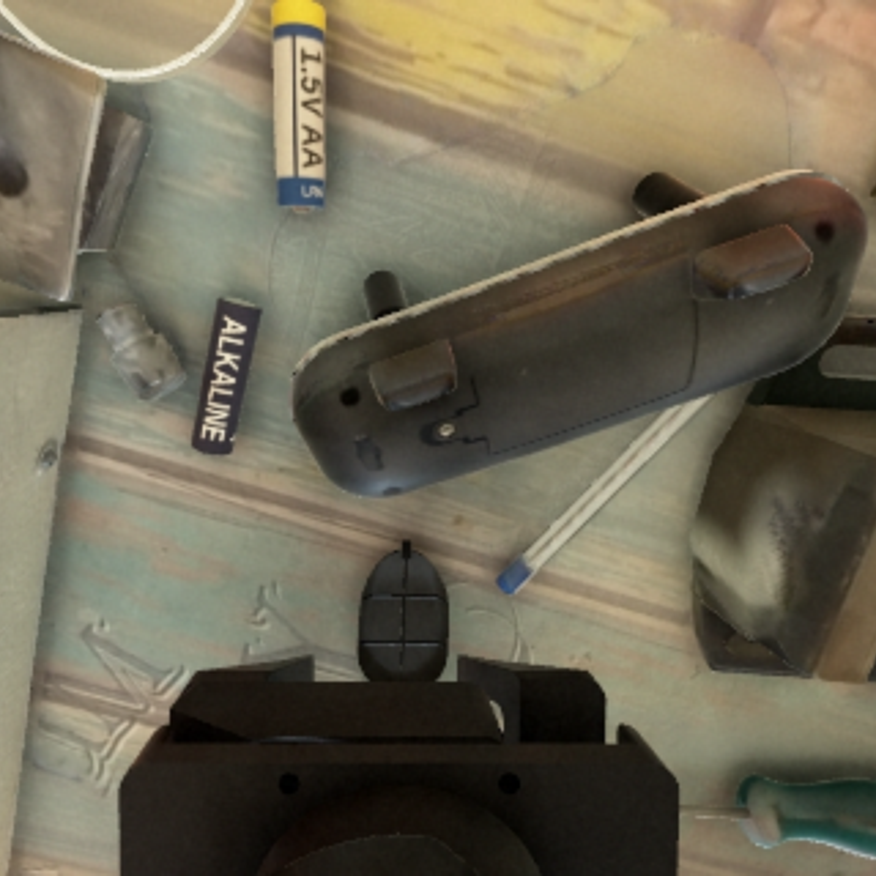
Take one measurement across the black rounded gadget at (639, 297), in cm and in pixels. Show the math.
True size ≈ 14.4 cm
Edge pixels: (290, 415), (867, 222)
Size in pixels = sqrt((867 - 290)^2 + (415 - 222)^2) = 608 px
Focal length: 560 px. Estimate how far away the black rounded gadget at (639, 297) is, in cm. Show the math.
Depth = focal length * true size / size in pixels = 560 * 14.4 / 608 = 13.3 cm
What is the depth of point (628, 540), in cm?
20.3
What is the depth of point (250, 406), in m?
0.19
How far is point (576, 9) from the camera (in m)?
0.15
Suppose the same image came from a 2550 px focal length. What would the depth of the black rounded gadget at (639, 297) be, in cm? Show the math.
Depth = focal length * true size / size in pixels = 2550 * 14.4 / 608 = 60.4 cm
